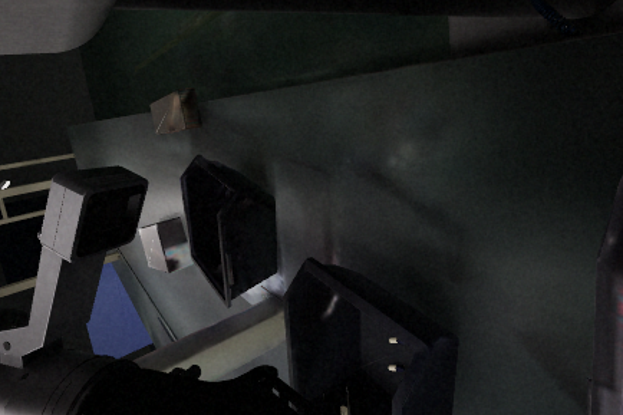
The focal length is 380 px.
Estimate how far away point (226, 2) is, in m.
0.229
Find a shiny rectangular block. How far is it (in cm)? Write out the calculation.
Location: (168, 249)
Edges: (159, 222), (173, 272)
Size in pixels = √((173 − 159)² + (272 − 222)²) = 52 px
True size ≈ 11.0 cm
Depth = focal length × true size / size in pixels = 380 × 11.0 / 52 = 80.4 cm
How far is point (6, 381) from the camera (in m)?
0.220
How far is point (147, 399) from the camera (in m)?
0.208
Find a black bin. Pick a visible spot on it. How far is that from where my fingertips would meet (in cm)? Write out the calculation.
Where the fingertips would meet: at (342, 395), depth ≈ 17.8 cm
Black bin: at (224, 254), depth ≈ 41.1 cm
Ahead = object depth − fingertip depth = 41.1 − 17.8 = 23.3 cm
Right of the fingertips ≈ -11.7 cm
Down from the fingertips ≈ -1.1 cm
Distance = √(ahead² + right² + down²) = √(23.3² + (-11.7)² + (-1.1)²) = 26.1 cm
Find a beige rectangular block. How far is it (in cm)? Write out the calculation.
Location: (187, 115)
Edges: (171, 92), (179, 130)
Size in pixels = √((179 − 171)² + (130 − 92)²) = 39 px
True size ≈ 6.2 cm
Depth = focal length × true size / size in pixels = 380 × 6.2 / 39 = 60.4 cm
